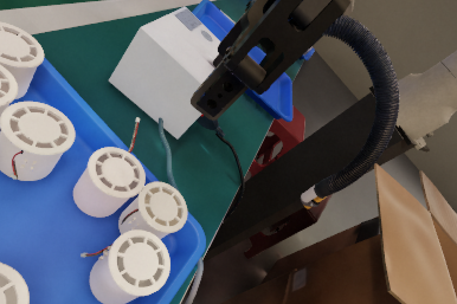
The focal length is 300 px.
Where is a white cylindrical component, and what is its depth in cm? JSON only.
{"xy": [110, 173], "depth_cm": 28.5}
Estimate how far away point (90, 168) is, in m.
0.273
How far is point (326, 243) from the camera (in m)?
1.378
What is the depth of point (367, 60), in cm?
37.3
